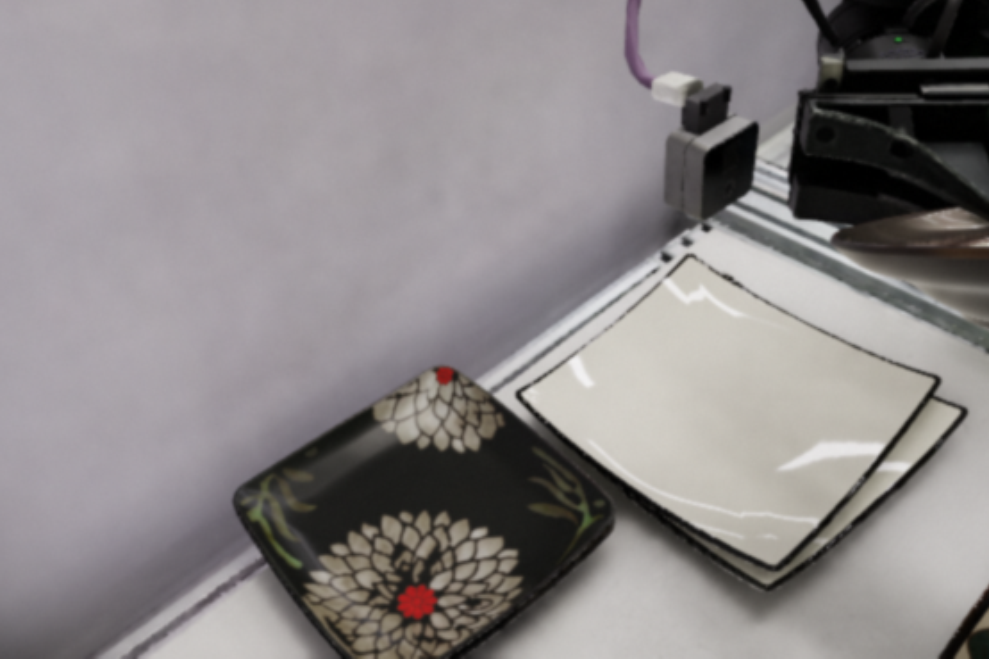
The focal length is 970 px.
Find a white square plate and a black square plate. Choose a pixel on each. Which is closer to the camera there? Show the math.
White square plate: at (727, 408), depth ≈ 69.6 cm
Black square plate: at (368, 558), depth ≈ 62.6 cm
Compare the depths: 62.6 < 69.6
Closer to the camera: black square plate
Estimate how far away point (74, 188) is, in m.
0.52
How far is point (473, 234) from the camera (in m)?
0.77
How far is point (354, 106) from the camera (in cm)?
62.5
